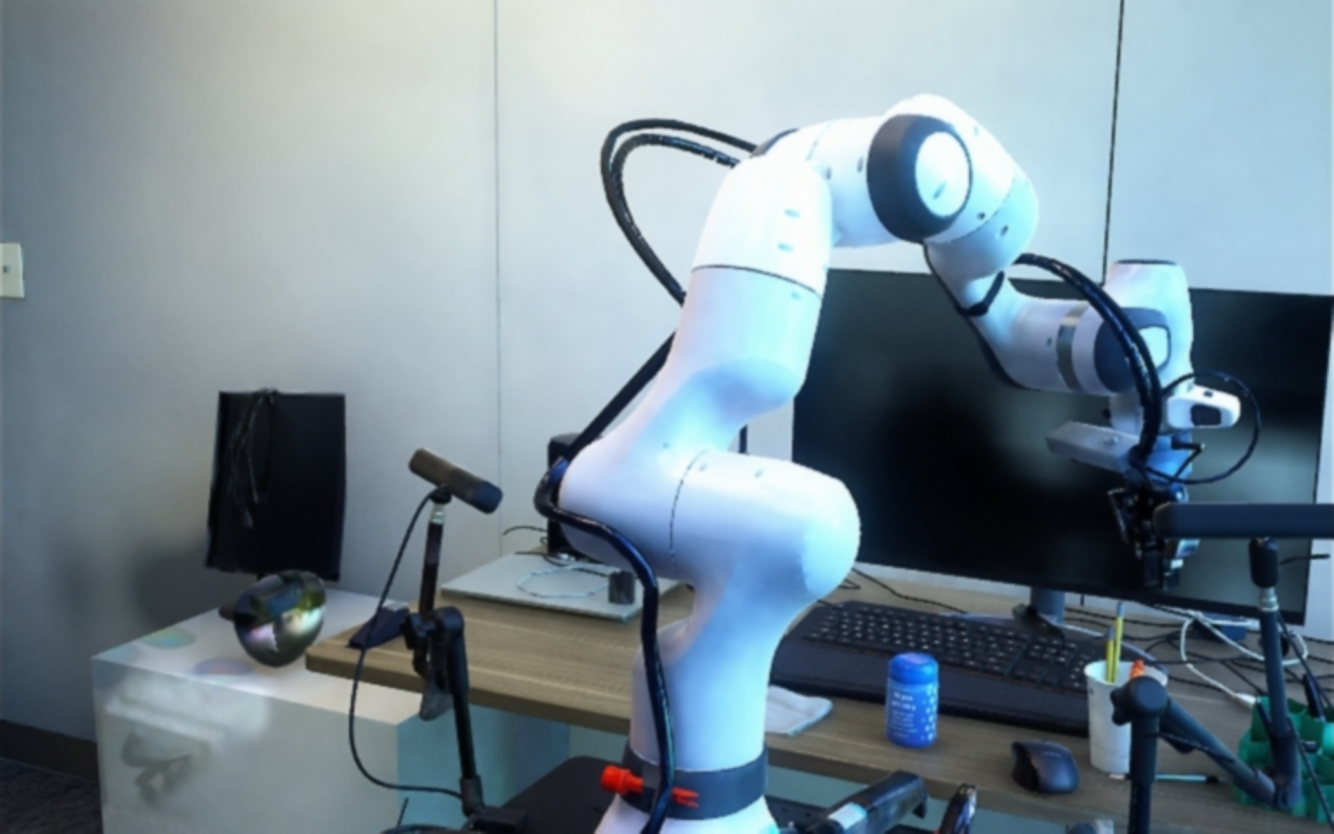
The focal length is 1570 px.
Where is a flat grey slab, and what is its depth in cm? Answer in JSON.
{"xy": [596, 608], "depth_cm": 226.6}
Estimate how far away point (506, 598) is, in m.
2.319
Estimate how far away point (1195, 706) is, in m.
1.970
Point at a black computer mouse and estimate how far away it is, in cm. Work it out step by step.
Position in the image: (1032, 760)
Edge pixels: (1010, 767), (1076, 767)
Size in pixels = 1076 − 1010 = 66 px
Real size ≈ 7.1 cm
Distance from the camera = focal length × real size / size in pixels = 1570 × 7.1 / 66 = 168.9 cm
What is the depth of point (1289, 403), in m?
1.959
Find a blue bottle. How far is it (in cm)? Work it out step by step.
Position in the image: (911, 720)
Edge pixels: (911, 653), (911, 748)
Size in pixels = 748 − 653 = 95 px
Real size ≈ 10.9 cm
Distance from the camera = focal length × real size / size in pixels = 1570 × 10.9 / 95 = 180.1 cm
